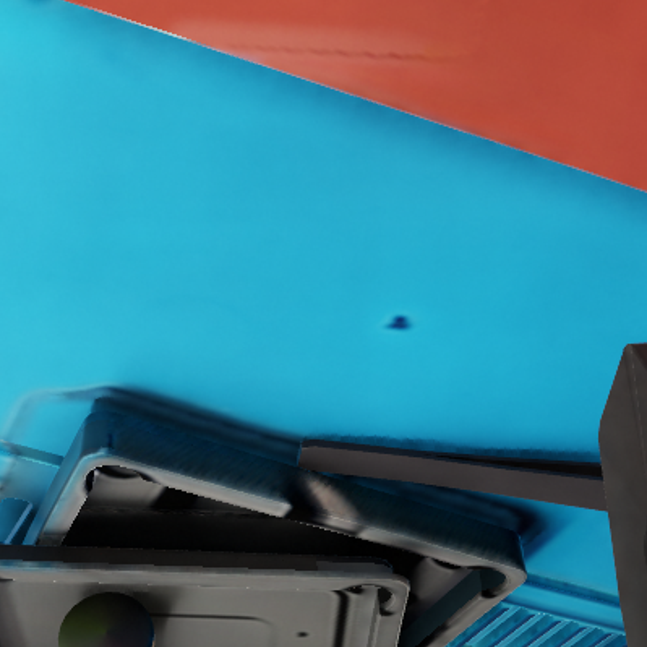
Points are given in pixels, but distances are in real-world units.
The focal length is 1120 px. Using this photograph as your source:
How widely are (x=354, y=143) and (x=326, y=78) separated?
19 mm

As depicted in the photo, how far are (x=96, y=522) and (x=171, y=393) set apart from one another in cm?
3.5

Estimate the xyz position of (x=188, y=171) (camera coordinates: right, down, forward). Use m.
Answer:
(-0.018, -0.021, 0.150)

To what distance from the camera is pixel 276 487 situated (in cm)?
19.1

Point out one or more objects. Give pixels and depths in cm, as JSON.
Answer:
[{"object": "dark grey tweezers", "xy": [333, 458], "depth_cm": 19.4}]

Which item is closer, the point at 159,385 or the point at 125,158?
the point at 125,158

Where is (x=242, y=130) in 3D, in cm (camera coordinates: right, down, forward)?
(-1.1, -2.5, 14.6)

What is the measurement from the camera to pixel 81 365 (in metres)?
0.180

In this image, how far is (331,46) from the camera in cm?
12.7

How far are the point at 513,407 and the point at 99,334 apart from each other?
7.0 cm

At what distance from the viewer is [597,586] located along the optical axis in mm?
235

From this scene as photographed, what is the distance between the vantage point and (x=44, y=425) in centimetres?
19.1

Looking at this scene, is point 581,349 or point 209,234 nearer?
point 209,234

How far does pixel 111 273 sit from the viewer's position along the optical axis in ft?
0.539

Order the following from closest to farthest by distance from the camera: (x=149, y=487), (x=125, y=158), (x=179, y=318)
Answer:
(x=125, y=158) < (x=179, y=318) < (x=149, y=487)

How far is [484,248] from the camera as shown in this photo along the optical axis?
163 mm

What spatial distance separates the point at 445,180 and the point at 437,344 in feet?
0.111

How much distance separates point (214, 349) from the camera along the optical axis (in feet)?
0.583
